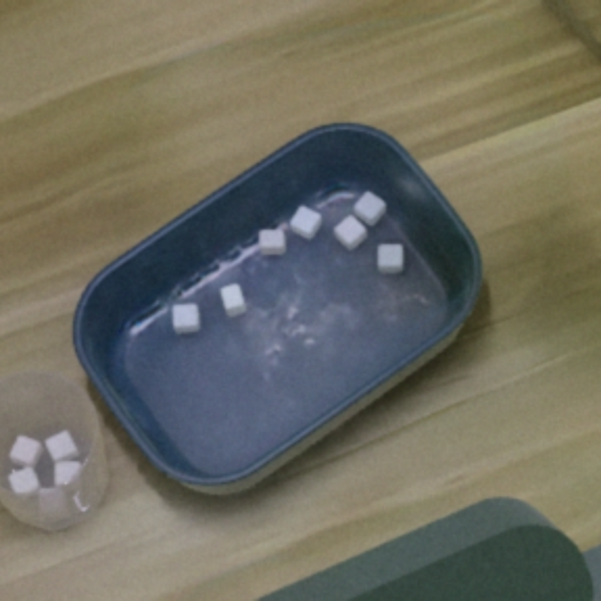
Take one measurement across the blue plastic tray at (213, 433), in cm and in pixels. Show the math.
Actual span ≈ 24.8 cm
Edge pixels: (117, 419), (442, 192)
Apparent span = √((442 − 117)² + (419 − 192)²) = 396 px
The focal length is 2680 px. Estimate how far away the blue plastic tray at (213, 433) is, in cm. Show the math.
Depth = focal length × actual span / apparent span = 2680 × 24.8 / 396 = 167.8 cm
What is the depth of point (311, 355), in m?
1.718
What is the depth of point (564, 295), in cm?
173.7
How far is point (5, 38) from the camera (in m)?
1.807
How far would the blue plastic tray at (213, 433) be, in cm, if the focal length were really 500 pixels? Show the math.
Depth = focal length × actual span / apparent span = 500 × 24.8 / 396 = 31.3 cm
